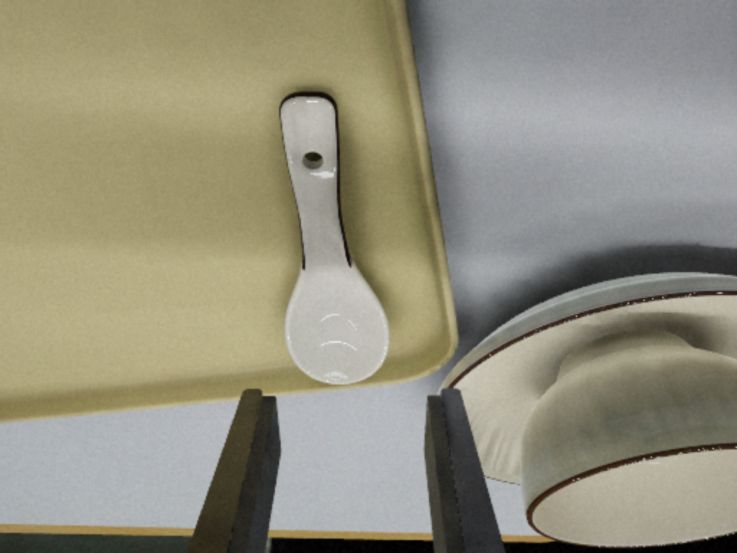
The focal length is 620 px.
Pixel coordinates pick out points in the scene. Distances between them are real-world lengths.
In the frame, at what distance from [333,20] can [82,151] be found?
0.092 m

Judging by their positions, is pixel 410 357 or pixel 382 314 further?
pixel 410 357

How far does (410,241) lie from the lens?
0.757 feet

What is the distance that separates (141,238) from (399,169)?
0.099 meters

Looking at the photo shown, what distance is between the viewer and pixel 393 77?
17.4cm

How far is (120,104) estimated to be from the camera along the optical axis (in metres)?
0.182

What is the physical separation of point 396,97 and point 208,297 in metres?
0.124

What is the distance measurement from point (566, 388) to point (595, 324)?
0.035 metres

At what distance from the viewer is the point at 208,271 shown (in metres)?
0.244

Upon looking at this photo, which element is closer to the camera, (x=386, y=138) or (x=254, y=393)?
(x=254, y=393)

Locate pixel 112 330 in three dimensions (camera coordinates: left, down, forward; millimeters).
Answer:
(114, 24, 277)

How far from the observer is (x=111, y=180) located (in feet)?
0.675

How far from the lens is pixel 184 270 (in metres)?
0.243

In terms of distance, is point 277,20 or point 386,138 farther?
point 386,138

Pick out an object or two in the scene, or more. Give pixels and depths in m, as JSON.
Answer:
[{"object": "white ceramic soup spoon", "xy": [317, 334], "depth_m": 0.264}, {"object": "white bowl", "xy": [657, 428], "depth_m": 0.214}]

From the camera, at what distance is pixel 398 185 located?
0.683 feet

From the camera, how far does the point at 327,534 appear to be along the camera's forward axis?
605 millimetres

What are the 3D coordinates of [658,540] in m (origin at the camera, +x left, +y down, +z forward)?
(-0.136, 0.124, 0.292)
